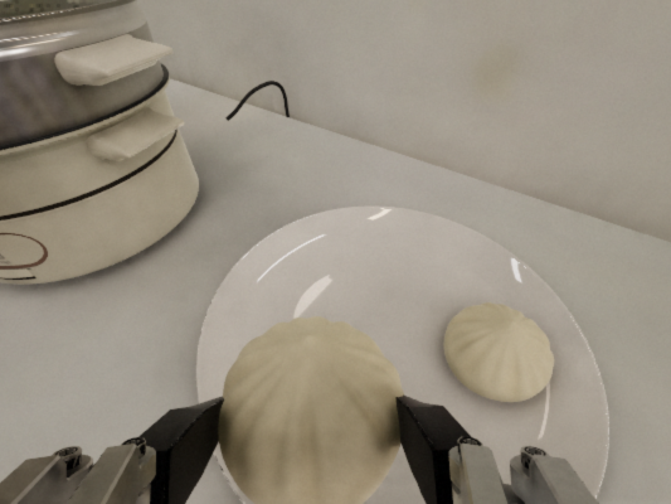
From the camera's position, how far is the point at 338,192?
447 mm

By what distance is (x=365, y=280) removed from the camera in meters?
0.323

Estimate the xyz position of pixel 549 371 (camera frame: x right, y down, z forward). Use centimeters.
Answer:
(15.3, 8.5, 22.8)

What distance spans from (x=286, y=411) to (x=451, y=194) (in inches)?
16.20

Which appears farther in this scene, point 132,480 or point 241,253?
point 241,253

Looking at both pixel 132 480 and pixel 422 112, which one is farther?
pixel 422 112

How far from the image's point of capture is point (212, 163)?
0.499 m

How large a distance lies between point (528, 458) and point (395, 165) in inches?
18.55

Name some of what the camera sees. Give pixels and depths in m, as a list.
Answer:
- white baozi (500, 372): 0.224 m
- cooking pot (79, 151): 0.261 m
- cream electric pot (140, 217): 0.330 m

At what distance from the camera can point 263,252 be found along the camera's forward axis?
322 mm

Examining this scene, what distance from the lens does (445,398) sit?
0.799ft

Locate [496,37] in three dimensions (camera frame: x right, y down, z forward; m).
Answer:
(0.187, -0.251, 0.368)

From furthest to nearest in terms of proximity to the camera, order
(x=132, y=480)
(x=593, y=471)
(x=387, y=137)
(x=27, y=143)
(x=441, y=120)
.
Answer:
1. (x=387, y=137)
2. (x=441, y=120)
3. (x=27, y=143)
4. (x=593, y=471)
5. (x=132, y=480)

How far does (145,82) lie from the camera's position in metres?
0.294

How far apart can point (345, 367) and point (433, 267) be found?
247 mm

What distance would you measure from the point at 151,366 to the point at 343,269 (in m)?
0.200

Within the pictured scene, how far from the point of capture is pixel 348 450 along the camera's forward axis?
0.326ft

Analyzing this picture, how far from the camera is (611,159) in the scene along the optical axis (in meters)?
0.375
